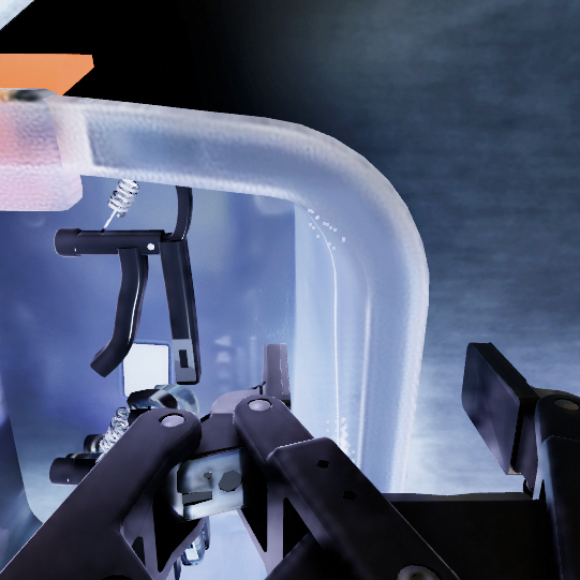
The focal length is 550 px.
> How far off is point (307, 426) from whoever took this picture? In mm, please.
354 mm, roughly.
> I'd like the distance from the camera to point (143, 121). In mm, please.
Around 130 mm.
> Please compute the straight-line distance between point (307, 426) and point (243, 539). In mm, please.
That's roughly 170 mm.
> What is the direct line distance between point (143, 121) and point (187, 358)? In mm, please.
Somewhere around 255 mm.
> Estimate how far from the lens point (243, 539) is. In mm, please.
I'd say 460 mm.
